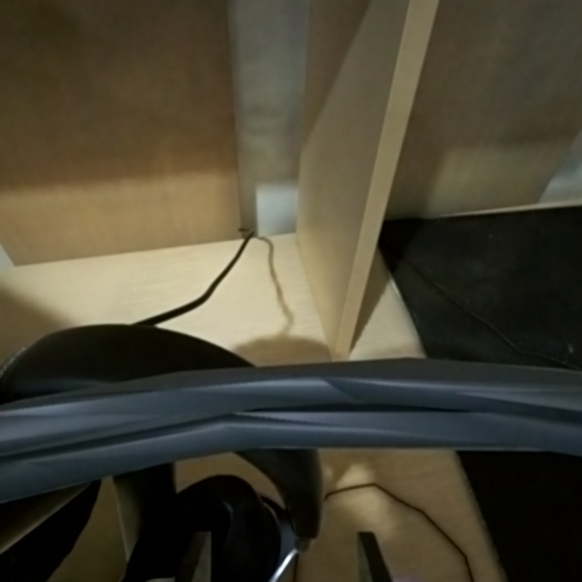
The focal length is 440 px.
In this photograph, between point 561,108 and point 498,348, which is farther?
point 561,108

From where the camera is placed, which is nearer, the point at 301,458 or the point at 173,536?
the point at 301,458

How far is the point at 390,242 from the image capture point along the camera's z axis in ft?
2.177

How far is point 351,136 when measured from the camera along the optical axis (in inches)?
14.11

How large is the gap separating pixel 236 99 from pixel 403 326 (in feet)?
1.166

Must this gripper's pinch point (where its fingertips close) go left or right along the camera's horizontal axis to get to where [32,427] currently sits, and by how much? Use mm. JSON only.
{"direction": "left", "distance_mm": 20}

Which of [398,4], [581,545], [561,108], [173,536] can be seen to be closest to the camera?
[398,4]

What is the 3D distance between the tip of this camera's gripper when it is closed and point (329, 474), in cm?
30.1

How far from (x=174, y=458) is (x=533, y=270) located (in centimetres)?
69.7

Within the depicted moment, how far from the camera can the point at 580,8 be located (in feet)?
1.642

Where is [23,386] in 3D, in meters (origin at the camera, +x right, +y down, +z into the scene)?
(-0.113, 0.040, 0.186)

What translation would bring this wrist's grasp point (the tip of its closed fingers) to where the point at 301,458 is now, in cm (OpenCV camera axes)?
(0.8, -2.5, 3.3)

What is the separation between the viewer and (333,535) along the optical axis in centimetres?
42.8

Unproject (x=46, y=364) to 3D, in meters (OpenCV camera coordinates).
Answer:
(-0.105, 0.032, 0.190)

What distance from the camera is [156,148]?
1.709ft

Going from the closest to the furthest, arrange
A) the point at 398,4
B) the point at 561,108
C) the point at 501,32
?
the point at 398,4 < the point at 501,32 < the point at 561,108

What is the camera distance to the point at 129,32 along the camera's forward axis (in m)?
0.424

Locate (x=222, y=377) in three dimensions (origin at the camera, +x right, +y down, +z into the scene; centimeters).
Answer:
(-0.7, 0.8, 4.2)

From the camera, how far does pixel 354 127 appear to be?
1.144ft

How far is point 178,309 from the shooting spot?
0.272m

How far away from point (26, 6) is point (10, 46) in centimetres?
4.2

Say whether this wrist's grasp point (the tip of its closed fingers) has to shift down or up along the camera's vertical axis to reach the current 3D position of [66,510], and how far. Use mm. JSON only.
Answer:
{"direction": "down", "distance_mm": 37}

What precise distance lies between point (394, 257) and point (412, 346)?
0.152 m

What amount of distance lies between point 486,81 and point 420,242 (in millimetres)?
227

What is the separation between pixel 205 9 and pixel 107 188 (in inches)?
9.44

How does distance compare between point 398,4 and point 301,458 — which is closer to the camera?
point 301,458

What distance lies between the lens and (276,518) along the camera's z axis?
30.4cm
